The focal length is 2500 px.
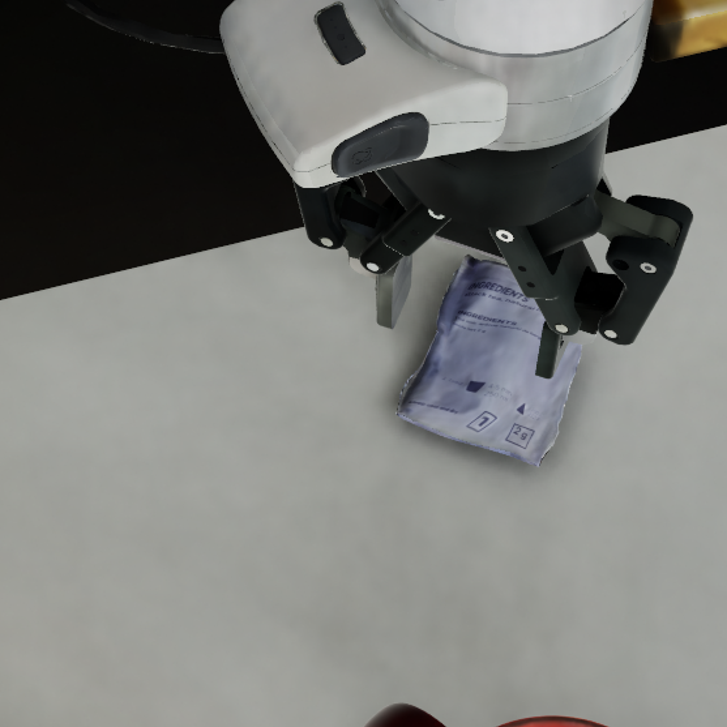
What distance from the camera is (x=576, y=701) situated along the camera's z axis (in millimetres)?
918

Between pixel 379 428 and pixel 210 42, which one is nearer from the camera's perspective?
pixel 210 42

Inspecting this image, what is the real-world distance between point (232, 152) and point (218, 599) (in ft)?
4.005

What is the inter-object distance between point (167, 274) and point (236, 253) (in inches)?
1.16

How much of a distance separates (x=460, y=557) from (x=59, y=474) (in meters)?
0.158

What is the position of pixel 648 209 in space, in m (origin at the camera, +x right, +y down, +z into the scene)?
(0.097, -0.053, 0.856)

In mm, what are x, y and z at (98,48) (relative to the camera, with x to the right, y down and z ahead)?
(-230, -274, 2178)

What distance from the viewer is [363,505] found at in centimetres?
95.7

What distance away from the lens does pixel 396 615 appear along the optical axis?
3.066 ft

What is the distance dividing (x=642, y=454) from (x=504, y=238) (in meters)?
0.150

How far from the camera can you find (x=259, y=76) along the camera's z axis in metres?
0.759

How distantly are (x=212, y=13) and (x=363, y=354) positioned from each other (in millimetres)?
1253

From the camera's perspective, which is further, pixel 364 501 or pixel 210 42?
pixel 364 501

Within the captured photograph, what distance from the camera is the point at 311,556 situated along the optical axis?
3.104 feet

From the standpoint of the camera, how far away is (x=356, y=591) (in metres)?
0.939

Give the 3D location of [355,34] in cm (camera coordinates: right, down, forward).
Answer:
(-0.2, -9.9, 75.7)

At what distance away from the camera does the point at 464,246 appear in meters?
0.884

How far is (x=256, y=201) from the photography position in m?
2.102

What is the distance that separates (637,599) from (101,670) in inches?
7.95

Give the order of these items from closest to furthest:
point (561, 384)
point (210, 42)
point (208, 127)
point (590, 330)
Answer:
point (210, 42)
point (590, 330)
point (561, 384)
point (208, 127)

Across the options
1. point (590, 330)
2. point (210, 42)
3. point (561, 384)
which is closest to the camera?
point (210, 42)

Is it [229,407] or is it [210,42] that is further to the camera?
[229,407]

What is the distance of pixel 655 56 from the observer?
3.443 feet
